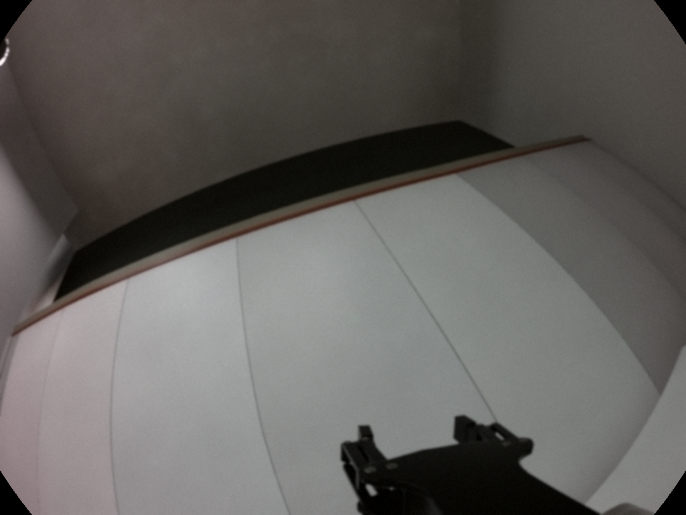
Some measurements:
3D distance between pixel 346,448 and pixel 293,485: 0.35 metres
depth at pixel 346,448: 0.12 metres
lens-to-pixel 226,54 distance: 1.33 metres
pixel 609,364 z-depth: 0.36 metres
